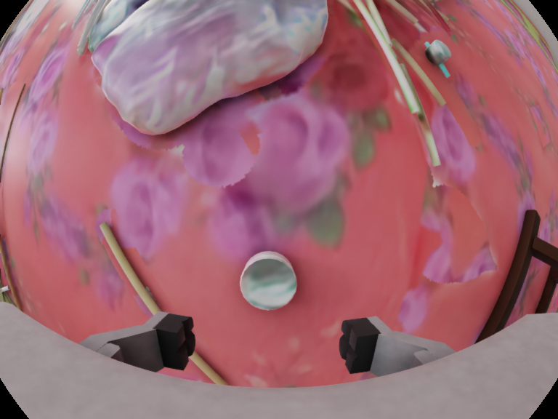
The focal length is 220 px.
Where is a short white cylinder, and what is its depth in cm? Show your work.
Location: (272, 273)
Edge pixels: (244, 268), (294, 293)
Span in pixels = √((294 - 244)² + (293 - 268)²) = 56 px
Actual span ≈ 4.0 cm
Distance from the camera = focal length · actual span / span in pixels = 220 · 4.0 / 56 = 15.7 cm
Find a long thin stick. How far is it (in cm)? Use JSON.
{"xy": [145, 295], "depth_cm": 16.7}
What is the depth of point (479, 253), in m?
0.187
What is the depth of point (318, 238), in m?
0.180
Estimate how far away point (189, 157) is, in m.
0.177
